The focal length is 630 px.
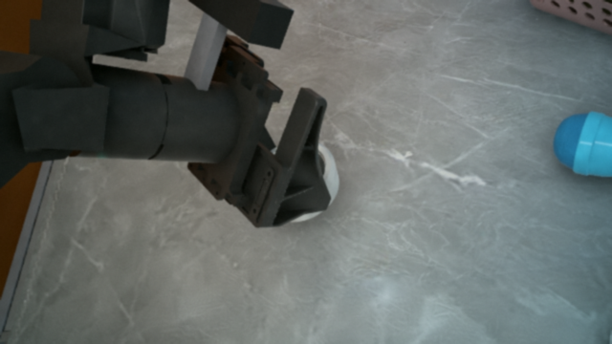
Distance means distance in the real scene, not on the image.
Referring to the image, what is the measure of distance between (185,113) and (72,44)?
0.080m

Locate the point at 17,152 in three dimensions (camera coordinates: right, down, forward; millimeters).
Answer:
(-141, -10, 308)

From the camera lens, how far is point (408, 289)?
1.634 ft

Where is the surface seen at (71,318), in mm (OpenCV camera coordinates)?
(-222, 139, 598)

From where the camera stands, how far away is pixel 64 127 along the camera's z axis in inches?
12.55

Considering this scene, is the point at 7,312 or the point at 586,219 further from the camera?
the point at 7,312

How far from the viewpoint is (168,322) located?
0.558 metres

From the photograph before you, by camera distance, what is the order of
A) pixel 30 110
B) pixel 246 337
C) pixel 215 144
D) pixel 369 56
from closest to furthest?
pixel 30 110 < pixel 215 144 < pixel 246 337 < pixel 369 56

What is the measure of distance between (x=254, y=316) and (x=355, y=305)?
0.088 meters

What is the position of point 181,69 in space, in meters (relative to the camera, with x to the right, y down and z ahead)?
(-0.146, -0.120, 0.740)

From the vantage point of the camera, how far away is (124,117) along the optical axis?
369 millimetres

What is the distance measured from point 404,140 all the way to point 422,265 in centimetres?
12.5

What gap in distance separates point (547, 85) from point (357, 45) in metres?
0.199

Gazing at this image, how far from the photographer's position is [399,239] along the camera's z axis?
1.719ft

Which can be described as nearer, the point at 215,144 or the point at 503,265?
the point at 215,144

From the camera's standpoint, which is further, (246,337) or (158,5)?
(246,337)

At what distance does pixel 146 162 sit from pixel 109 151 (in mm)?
303

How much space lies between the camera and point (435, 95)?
591 millimetres

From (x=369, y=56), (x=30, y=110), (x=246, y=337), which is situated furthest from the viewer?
(x=369, y=56)

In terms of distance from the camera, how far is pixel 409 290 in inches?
19.56

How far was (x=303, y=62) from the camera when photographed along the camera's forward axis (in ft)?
2.216

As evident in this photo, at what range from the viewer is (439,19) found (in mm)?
641

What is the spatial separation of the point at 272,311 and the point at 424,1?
1.174ft
